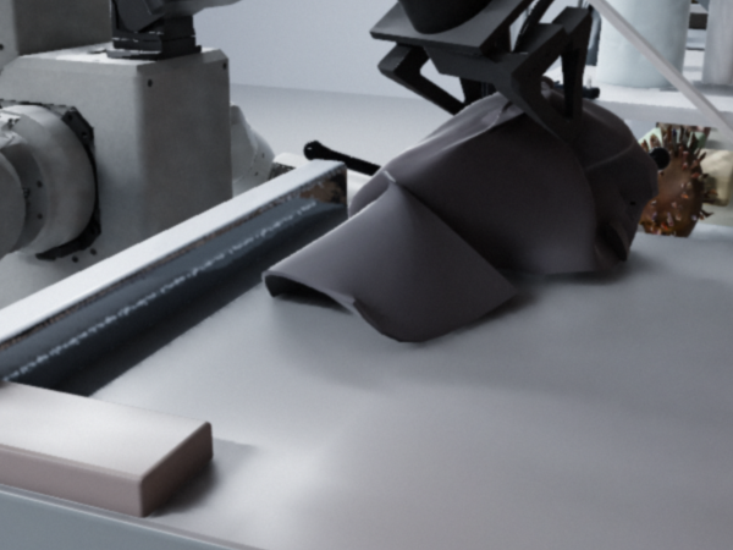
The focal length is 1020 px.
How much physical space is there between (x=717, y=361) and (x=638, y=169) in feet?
0.648

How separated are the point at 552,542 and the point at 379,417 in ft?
0.404

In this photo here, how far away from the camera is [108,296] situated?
1.844ft

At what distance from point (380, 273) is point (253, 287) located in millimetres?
120

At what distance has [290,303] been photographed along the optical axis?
634 mm

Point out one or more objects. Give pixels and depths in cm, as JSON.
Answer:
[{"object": "grey cloth cap", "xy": [404, 269], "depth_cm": 58.3}]

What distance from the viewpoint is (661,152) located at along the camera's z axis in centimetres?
94.8

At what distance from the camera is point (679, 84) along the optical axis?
4.933 feet

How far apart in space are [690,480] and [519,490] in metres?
0.074

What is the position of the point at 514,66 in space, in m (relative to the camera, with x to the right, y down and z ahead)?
(0.081, -0.114, 0.562)

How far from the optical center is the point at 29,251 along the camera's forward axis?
3.539 ft

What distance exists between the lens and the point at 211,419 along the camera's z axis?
484 mm

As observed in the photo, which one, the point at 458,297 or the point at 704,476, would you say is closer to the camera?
the point at 704,476

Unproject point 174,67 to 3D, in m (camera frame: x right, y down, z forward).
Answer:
(-0.201, -0.216, 1.073)

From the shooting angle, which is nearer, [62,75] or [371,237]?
[371,237]

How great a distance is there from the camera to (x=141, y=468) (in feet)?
1.324

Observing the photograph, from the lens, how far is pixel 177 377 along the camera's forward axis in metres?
0.530

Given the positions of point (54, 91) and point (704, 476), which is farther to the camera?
point (54, 91)
